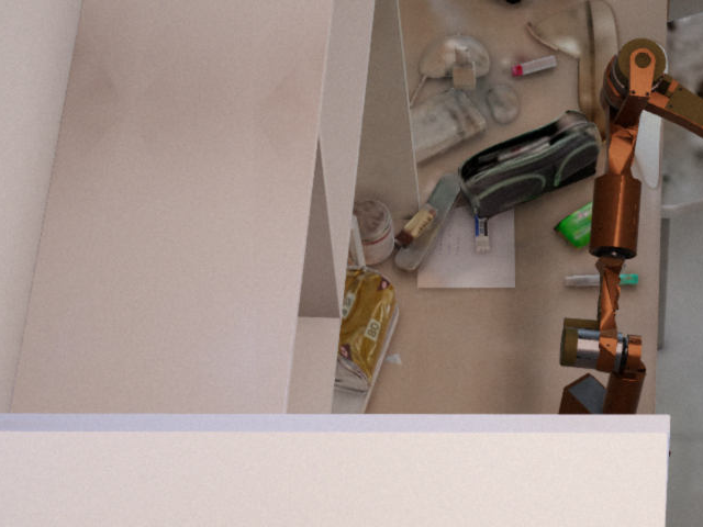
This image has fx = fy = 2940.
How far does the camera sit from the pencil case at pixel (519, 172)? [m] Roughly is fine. 4.2m.
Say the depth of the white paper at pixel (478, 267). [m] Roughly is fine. 4.2m.
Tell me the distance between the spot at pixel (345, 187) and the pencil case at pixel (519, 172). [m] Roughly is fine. 0.7m.
